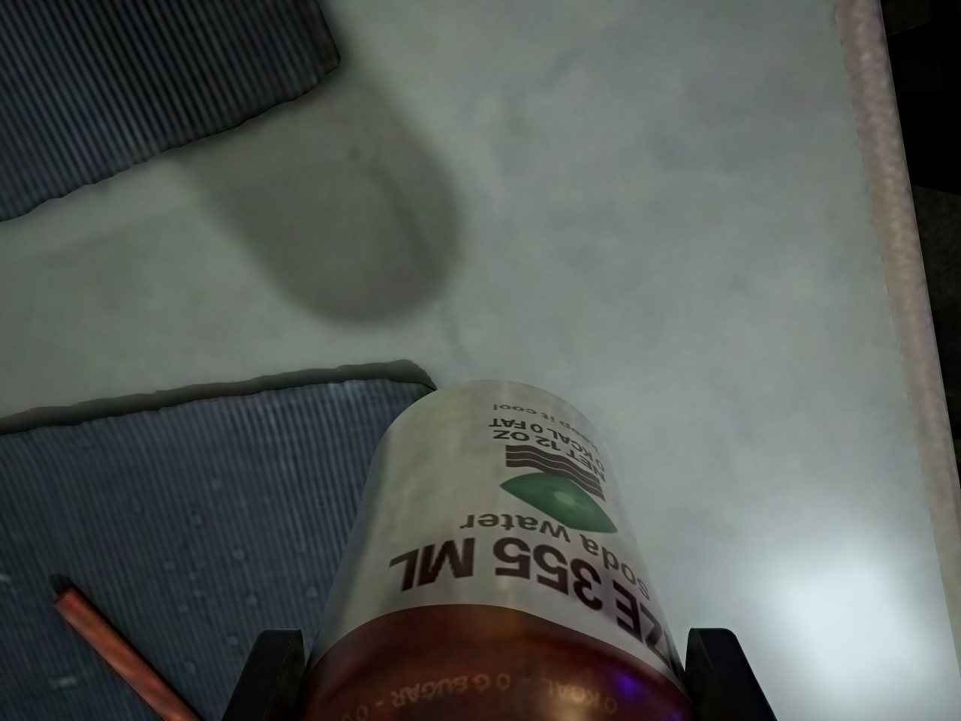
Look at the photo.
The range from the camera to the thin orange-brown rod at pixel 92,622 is 301 millimeters.
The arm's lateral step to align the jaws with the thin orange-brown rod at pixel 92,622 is 147 millimeters left.
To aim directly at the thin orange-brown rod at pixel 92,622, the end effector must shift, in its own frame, down.
